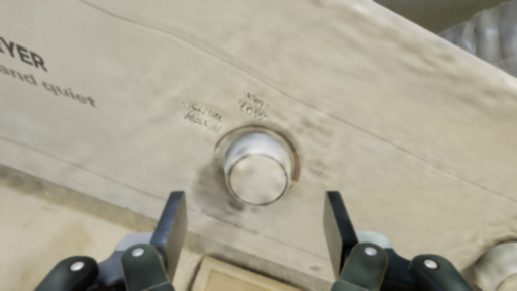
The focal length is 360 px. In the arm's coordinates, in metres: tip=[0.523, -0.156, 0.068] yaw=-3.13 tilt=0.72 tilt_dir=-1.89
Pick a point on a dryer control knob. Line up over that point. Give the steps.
Dryer control knob: pixel (254, 182)
Where the gripper would land: (234, 206)
Gap right in the picture ≈ 0.004 m
Gap up in the picture ≈ 0.010 m
Picture right, in the arm's axes = (cos(yaw), sin(yaw)) = (cos(-3.13), sin(-3.13)) = (-1.000, -0.012)
Picture up, in the arm's axes = (-sin(yaw), cos(yaw)) = (0.012, -1.000)
Move = gap right · picture right + gap up · picture up = 0.004 · (-1.000, -0.012) + 0.010 · (0.012, -1.000) = (-0.004, -0.010) m
Goal = tip + move = (0.523, -0.156) + (-0.004, -0.010) = (0.519, -0.166) m
Distance to move = √((-0.004)² + (-0.010)²) = 0.011 m
Already lined up (within 0.02 m)? 0.011 < 0.02, so yes
